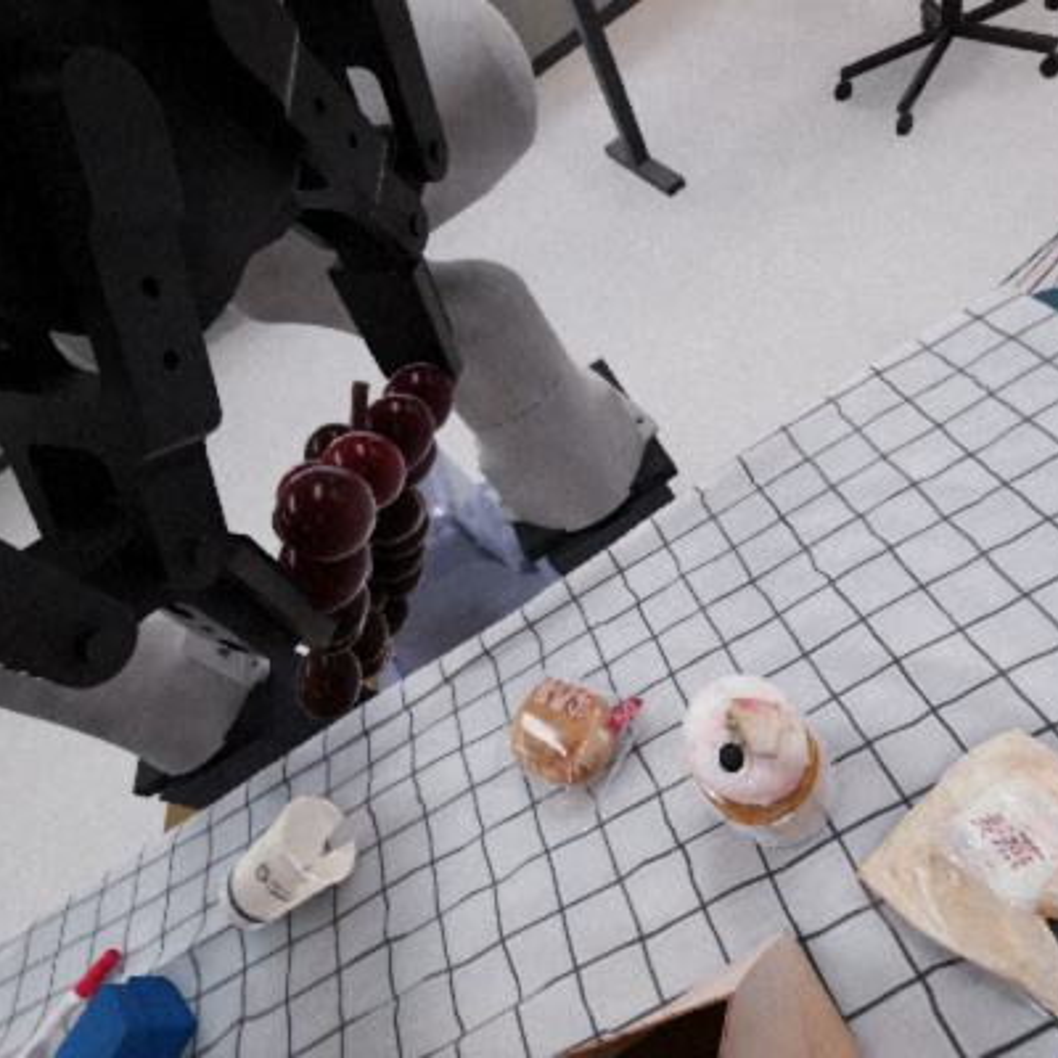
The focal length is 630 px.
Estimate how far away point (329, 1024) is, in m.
0.47
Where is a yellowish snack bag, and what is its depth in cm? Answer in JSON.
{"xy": [940, 868], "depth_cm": 34.0}
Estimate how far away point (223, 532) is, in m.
0.10
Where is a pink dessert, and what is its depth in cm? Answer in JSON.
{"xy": [763, 731], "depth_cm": 33.5}
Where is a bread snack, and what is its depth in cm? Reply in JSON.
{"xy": [569, 723], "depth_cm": 46.0}
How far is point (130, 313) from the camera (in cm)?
7.7
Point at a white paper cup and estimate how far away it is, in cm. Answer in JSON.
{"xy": [313, 818], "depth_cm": 55.1}
